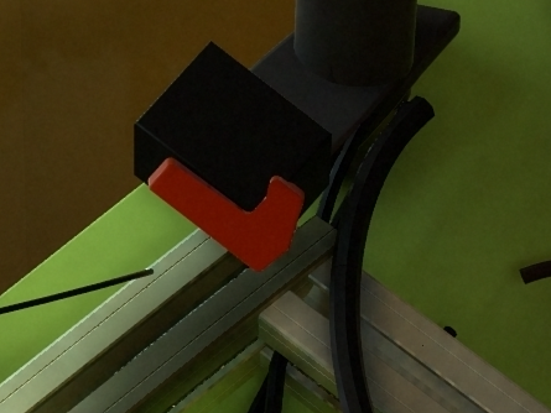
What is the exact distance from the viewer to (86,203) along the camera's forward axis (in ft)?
7.911

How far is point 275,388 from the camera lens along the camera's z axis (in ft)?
5.203

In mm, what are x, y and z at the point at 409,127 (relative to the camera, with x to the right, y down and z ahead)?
(45, -26, 1623)

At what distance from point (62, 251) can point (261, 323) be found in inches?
3.60

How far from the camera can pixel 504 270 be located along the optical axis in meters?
1.642

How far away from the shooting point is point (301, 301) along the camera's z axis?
1587 mm

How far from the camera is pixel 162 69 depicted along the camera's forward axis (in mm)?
2390

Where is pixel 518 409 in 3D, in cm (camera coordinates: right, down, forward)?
(7.8, 6.5, 156.2)

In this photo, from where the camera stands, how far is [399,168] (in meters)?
1.669

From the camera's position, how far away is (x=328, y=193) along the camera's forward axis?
1.646 m

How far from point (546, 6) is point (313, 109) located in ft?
0.335

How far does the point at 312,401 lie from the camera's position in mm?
1597

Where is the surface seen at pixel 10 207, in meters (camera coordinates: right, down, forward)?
(-0.129, 0.000, 2.356)

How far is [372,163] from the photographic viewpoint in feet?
5.284
